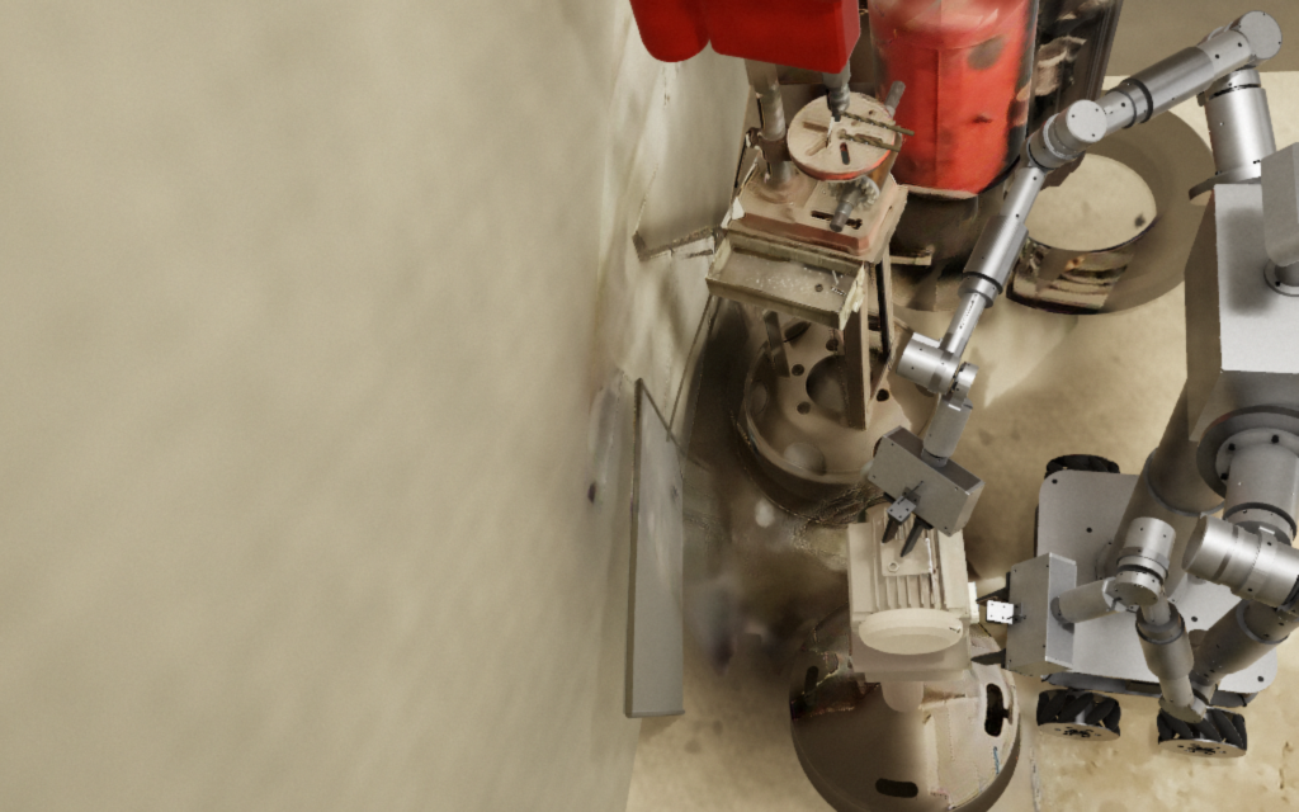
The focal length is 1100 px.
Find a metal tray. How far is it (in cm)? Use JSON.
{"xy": [763, 291], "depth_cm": 230.8}
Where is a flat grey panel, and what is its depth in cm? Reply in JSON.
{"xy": [650, 470], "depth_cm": 259.1}
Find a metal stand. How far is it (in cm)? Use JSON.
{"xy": [856, 347], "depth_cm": 252.8}
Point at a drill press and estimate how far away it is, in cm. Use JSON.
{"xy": [783, 38], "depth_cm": 184.5}
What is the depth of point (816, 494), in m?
2.97
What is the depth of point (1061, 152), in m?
1.49
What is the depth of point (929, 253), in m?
3.22
